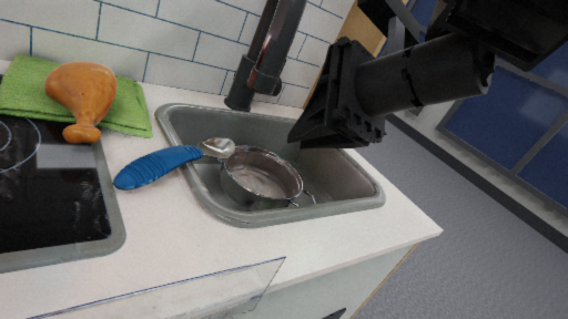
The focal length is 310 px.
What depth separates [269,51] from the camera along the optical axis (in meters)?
0.25

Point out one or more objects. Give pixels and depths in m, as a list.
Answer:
- tap spout (266, 54): 0.254 m
- drumstick (61, 85): 0.230 m
- blue handled spoon (133, 171): 0.213 m

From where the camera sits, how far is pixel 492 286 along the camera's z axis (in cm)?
155.4

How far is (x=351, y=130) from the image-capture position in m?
0.31

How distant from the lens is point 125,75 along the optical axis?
13.48 inches

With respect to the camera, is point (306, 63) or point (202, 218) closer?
point (202, 218)

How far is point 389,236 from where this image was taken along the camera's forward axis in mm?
303

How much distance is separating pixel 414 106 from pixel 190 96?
253mm

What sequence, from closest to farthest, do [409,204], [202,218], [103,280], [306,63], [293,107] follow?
[103,280], [202,218], [409,204], [306,63], [293,107]

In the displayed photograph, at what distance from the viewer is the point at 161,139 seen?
280mm

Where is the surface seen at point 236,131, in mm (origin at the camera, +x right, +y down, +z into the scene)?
(-59, -36, 392)

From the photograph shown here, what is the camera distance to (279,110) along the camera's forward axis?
0.47 meters

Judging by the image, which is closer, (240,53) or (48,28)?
(48,28)

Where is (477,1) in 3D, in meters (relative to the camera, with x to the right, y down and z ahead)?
(0.131, -0.107, 0.210)

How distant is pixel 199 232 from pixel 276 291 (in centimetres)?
7.5

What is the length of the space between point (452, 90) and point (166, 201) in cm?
24.1

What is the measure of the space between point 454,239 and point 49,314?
6.711 ft

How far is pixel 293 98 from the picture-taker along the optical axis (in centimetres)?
49.5
